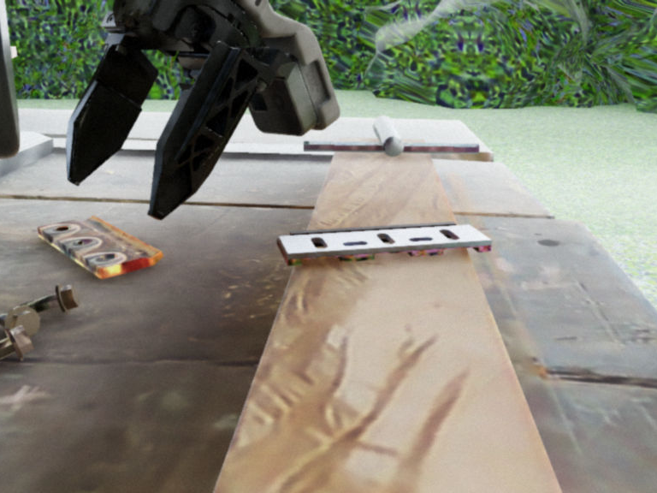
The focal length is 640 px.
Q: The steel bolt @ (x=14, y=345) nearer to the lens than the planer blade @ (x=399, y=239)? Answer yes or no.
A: Yes.
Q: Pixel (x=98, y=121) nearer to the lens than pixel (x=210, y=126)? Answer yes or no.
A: No.
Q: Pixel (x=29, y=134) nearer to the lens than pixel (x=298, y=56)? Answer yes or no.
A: No.
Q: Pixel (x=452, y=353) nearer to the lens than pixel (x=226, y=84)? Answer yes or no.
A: Yes.
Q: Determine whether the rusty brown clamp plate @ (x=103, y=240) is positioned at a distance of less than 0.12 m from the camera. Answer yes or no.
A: No.
